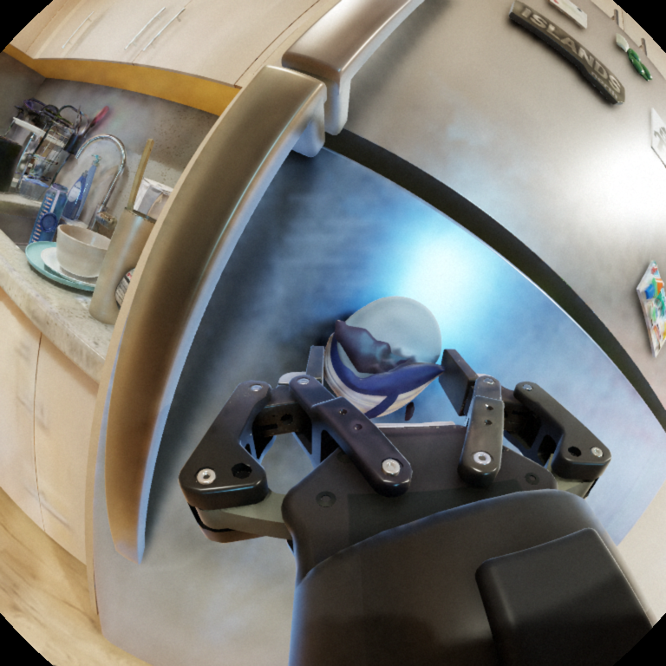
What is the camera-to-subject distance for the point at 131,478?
140 mm

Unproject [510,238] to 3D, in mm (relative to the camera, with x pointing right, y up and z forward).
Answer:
(120, 65, 172)

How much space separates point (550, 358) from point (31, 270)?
0.773 meters

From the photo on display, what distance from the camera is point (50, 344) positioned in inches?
14.06

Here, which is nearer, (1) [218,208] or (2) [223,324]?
(1) [218,208]

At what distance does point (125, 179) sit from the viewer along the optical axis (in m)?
0.837

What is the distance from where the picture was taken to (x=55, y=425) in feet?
1.258

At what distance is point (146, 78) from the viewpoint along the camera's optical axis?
2.036ft

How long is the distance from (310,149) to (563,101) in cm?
22.6

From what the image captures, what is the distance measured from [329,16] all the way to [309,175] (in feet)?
0.317

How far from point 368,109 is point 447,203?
83 millimetres

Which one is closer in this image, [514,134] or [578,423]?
[578,423]

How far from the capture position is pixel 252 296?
17.1 cm

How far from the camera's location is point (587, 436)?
7.7 centimetres

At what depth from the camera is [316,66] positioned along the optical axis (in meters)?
0.096

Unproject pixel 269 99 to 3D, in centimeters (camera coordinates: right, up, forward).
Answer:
(-2.6, 9.7, 9.6)

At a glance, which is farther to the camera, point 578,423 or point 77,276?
point 77,276
